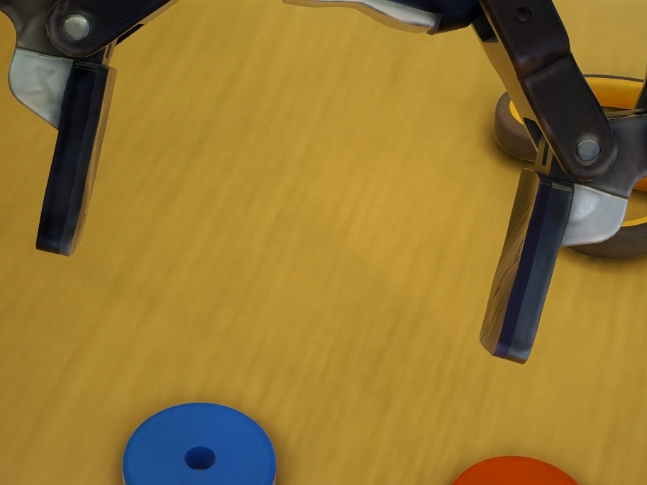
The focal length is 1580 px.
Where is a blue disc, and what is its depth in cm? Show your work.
Location: (239, 440)
Endpoints: (122, 471), (275, 471)
Size in the image = 275 - 122 = 153 px
Actual size: about 3.8 cm
Depth = focal length * actual size / size in the image = 1580 * 3.8 / 153 = 39.2 cm
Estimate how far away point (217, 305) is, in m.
0.439
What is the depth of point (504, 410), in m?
0.421
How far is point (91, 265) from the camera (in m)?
0.446
